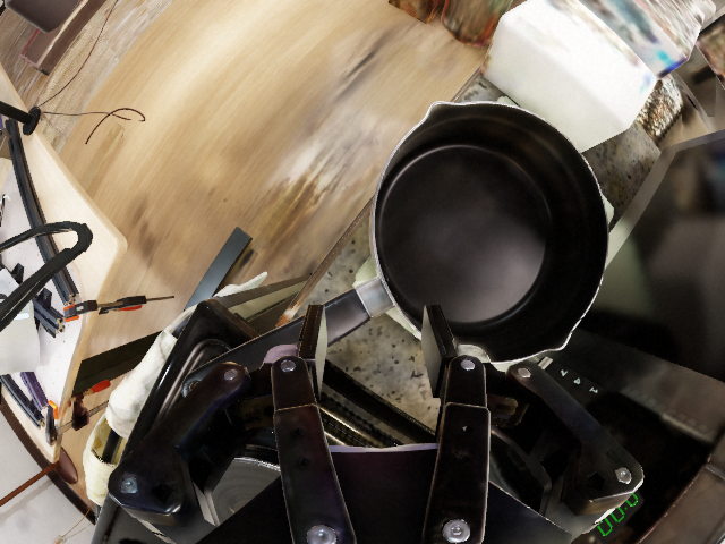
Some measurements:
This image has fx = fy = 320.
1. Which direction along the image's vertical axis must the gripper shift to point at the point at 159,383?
down
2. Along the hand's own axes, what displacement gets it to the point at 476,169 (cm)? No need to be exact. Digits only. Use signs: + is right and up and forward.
(11, 5, 19)
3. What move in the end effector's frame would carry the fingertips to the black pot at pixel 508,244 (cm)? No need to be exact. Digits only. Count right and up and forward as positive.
(14, -2, 17)
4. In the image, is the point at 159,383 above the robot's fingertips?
no
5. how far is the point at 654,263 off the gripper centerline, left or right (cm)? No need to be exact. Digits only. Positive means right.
26
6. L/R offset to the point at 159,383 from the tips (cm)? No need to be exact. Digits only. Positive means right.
-21
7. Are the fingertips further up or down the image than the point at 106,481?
up
